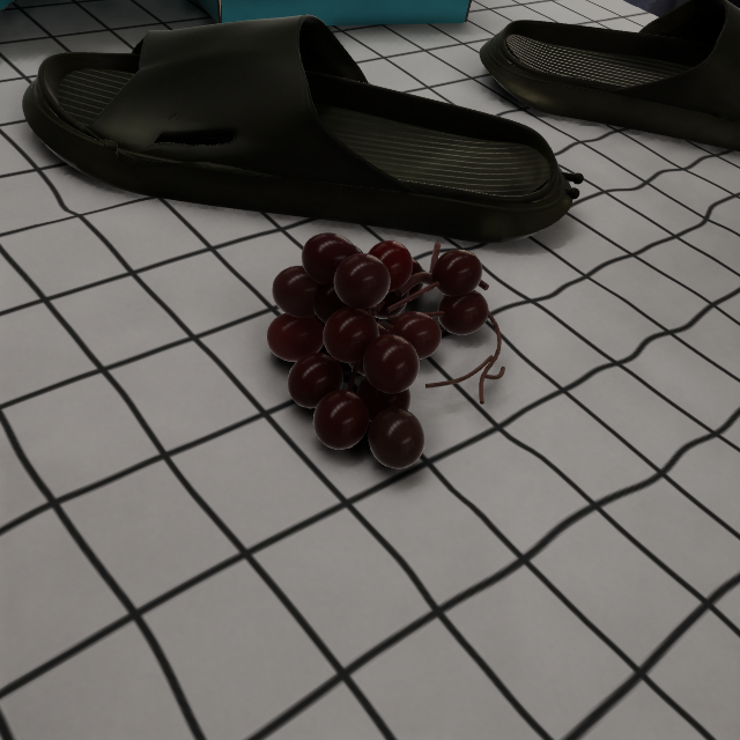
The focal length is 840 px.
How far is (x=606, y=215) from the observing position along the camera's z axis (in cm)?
45.1

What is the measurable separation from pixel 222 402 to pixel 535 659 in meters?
0.139

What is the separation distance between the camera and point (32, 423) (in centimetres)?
28.3

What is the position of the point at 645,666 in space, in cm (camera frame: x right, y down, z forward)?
(8.3, 8.9, 25.1)

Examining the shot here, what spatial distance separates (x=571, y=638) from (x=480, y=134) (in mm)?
289

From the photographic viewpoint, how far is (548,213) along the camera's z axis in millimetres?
408

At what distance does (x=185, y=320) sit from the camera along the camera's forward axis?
1.098 ft

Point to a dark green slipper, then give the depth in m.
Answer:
(683, 50), 0.594 m

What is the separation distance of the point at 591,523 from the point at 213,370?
0.148m

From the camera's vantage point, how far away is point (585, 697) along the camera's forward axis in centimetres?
23.9

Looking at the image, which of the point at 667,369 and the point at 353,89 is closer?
the point at 667,369

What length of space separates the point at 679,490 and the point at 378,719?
14.5cm

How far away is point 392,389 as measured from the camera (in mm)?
286

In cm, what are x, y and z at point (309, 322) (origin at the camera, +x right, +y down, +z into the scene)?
(-2.3, -1.8, 31.7)

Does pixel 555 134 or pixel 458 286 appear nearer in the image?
pixel 458 286

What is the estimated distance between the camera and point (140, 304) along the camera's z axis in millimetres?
338

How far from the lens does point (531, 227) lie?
1.328 ft

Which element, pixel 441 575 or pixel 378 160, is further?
pixel 378 160
